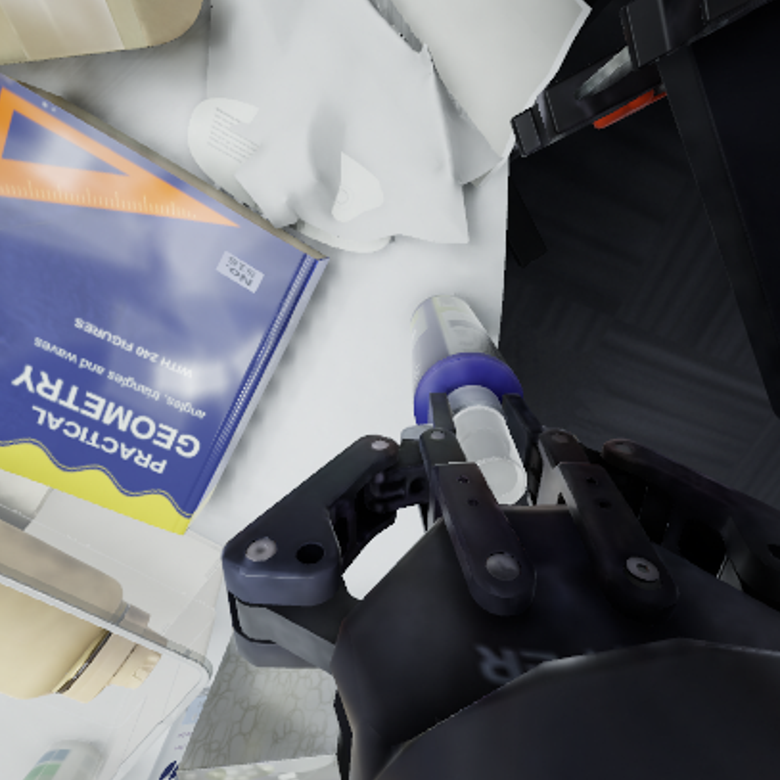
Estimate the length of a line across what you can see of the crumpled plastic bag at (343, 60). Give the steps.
Real size ≈ 12.1 cm
Opposite edges: (237, 132), (404, 19)
Size in pixels = √((404 - 237)² + (132 - 19)²) = 202 px
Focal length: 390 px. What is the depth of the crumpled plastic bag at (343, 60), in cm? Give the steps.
Depth = focal length × real size / size in pixels = 390 × 12.1 / 202 = 23.4 cm
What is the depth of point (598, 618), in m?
0.068
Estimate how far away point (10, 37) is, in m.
0.190
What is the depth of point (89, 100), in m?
0.246
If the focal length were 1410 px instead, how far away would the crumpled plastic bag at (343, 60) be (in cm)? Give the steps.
Depth = focal length × real size / size in pixels = 1410 × 12.1 / 202 = 84.5 cm
